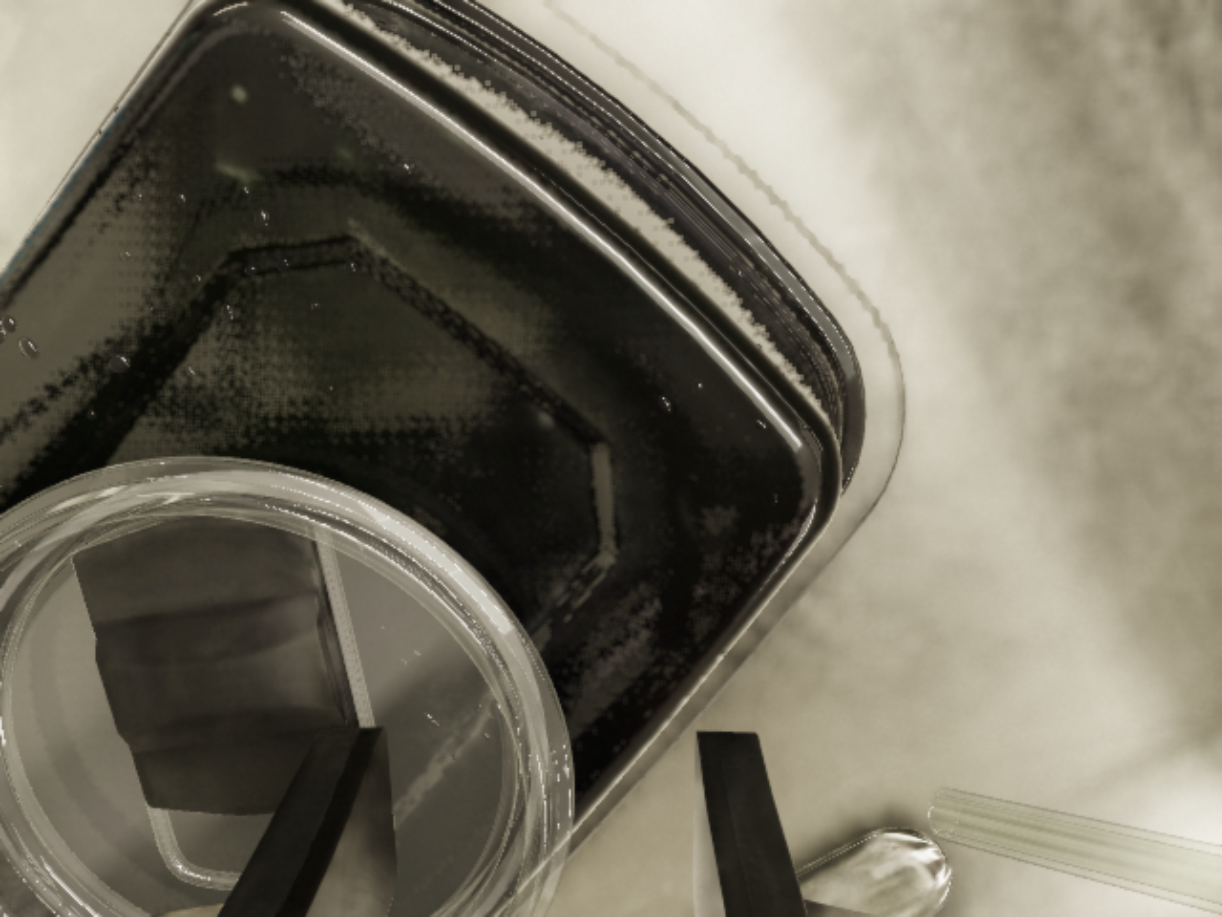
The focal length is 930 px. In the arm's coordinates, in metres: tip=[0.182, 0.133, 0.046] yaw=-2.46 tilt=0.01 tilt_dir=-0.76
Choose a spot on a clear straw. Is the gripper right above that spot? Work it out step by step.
Clear straw: at (1140, 860)
Spot straight below the gripper: (547, 762)
Gap right in the picture ≈ 0.095 m
Gap up in the picture ≈ -0.037 m
Picture right, in the arm's axes = (cos(yaw), sin(yaw)) = (cos(-2.46), sin(-2.46)) = (-0.777, -0.630)
Picture up, in the arm's axes = (-sin(yaw), cos(yaw)) = (0.630, -0.777)
Move = gap right × picture right + gap up × picture up = 0.095 × (-0.777, -0.630) + (-0.037) × (0.630, -0.777) = (-0.097, -0.031) m
Goal = tip + move = (0.182, 0.133) + (-0.097, -0.031) = (0.085, 0.102) m
Length of the move = √((-0.097)² + (-0.031)²) = 0.102 m
Lined up (within 0.02 m)? 0.102 ≥ 0.02, so no
